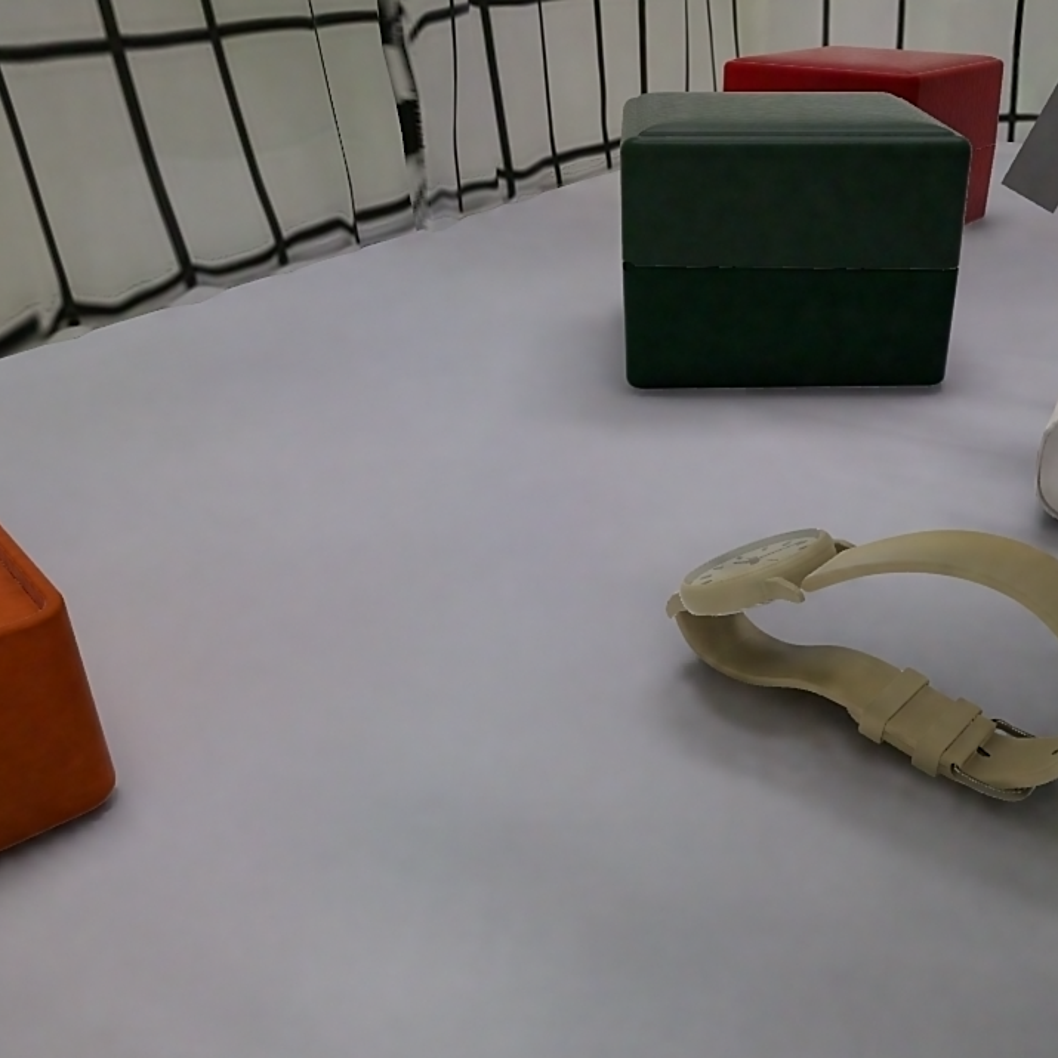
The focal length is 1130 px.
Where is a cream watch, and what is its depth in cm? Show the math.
Position in the image: (1024, 758)
Edges: (858, 730), (957, 529)
Size in pixels = √((957 − 858)² + (730 − 529)²) = 224 px
Physical size ≈ 4.2 cm
Depth = focal length × physical size / size in pixels = 1130 × 4.2 / 224 = 21.2 cm
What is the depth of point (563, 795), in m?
0.197
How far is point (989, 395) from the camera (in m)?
0.370
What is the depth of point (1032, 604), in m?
0.177
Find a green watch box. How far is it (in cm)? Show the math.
Position in the image: (712, 267)
Edges: (621, 240), (961, 240)
Size in pixels = 961 − 621 = 340 px
Physical size ≈ 10.5 cm
Depth = focal length × physical size / size in pixels = 1130 × 10.5 / 340 = 34.9 cm
